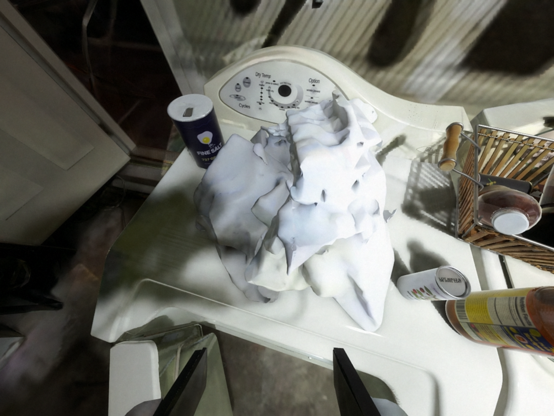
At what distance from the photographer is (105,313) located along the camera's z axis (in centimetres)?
33.5

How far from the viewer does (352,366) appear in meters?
0.086

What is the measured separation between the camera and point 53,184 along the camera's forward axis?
1054mm

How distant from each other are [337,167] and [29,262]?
1.828 metres

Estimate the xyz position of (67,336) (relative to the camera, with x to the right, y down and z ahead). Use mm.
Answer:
(-1204, 739, 1009)

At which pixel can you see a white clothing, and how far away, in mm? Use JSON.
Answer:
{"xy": [353, 253], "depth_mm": 264}

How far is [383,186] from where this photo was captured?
0.312m

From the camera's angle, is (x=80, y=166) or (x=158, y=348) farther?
(x=80, y=166)

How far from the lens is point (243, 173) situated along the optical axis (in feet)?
1.063

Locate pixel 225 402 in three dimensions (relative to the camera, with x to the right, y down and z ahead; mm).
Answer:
(-151, 566, 513)

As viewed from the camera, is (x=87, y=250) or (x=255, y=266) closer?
(x=255, y=266)

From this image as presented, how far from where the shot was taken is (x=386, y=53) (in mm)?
562

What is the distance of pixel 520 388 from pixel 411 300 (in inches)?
6.17

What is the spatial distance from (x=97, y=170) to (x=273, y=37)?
1.452 metres

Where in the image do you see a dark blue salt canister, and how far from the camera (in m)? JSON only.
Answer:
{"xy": [187, 114], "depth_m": 0.325}

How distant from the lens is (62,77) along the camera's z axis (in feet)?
3.263

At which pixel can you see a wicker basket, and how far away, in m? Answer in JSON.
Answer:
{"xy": [475, 230], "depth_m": 0.346}

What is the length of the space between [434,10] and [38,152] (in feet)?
5.944

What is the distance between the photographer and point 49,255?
114.0cm

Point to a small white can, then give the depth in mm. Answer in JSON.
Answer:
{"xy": [424, 286], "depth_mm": 253}

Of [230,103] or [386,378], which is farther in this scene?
[230,103]
